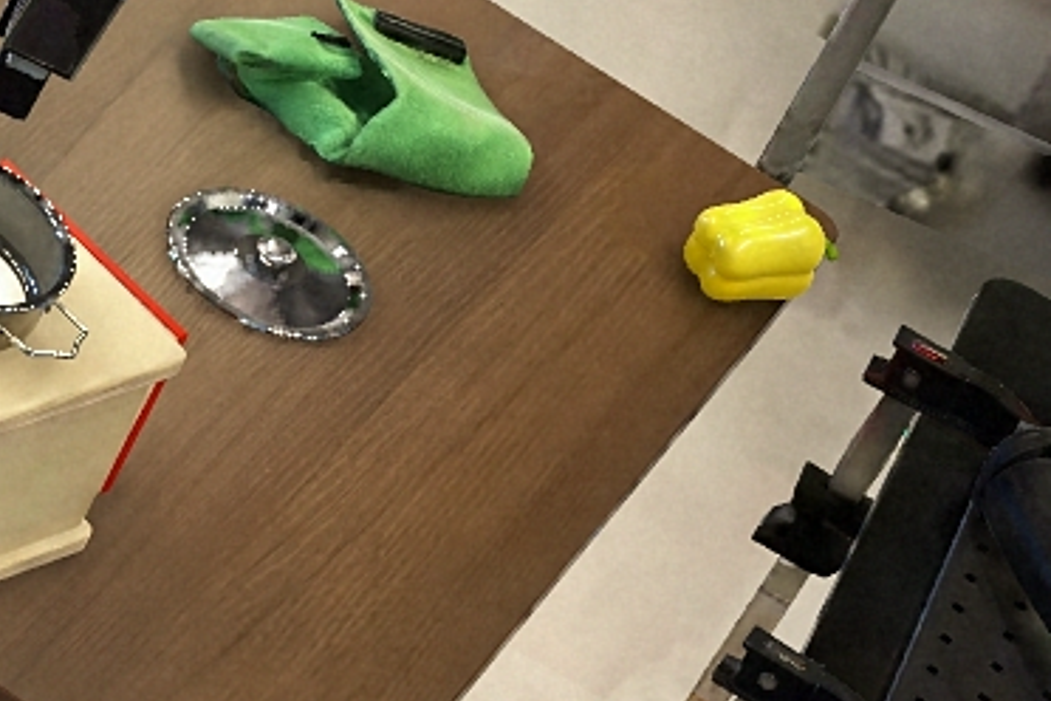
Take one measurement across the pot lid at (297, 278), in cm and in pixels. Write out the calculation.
True size ≈ 9.9 cm
Edge pixels: (169, 214), (368, 313)
Size in pixels = √((368 − 169)² + (313 − 214)²) = 222 px
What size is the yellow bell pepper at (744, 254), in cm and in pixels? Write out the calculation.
True size ≈ 6.3 cm
Edge pixels: (692, 269), (824, 233)
Size in pixels = √((824 − 692)² + (269 − 233)²) = 137 px
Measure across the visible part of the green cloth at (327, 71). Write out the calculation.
True size ≈ 16.4 cm
Edge pixels: (206, 19), (531, 159)
Size in pixels = √((531 − 206)² + (159 − 19)²) = 354 px
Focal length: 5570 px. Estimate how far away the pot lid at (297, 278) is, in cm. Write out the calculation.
Distance from the camera = focal length × true size / size in pixels = 5570 × 9.9 / 222 = 248.4 cm
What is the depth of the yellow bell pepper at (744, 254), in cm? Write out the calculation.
Distance from the camera = focal length × true size / size in pixels = 5570 × 6.3 / 137 = 256.1 cm
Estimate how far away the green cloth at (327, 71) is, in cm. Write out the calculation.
Distance from the camera = focal length × true size / size in pixels = 5570 × 16.4 / 354 = 258.0 cm
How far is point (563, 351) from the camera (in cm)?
251.3
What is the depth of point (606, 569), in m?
3.611
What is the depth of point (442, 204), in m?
2.566
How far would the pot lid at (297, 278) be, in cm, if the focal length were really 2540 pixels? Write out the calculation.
Distance from the camera = focal length × true size / size in pixels = 2540 × 9.9 / 222 = 113.3 cm
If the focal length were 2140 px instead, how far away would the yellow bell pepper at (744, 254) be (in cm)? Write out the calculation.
Distance from the camera = focal length × true size / size in pixels = 2140 × 6.3 / 137 = 98.4 cm
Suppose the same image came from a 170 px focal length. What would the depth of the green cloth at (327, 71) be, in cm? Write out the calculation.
Distance from the camera = focal length × true size / size in pixels = 170 × 16.4 / 354 = 7.9 cm
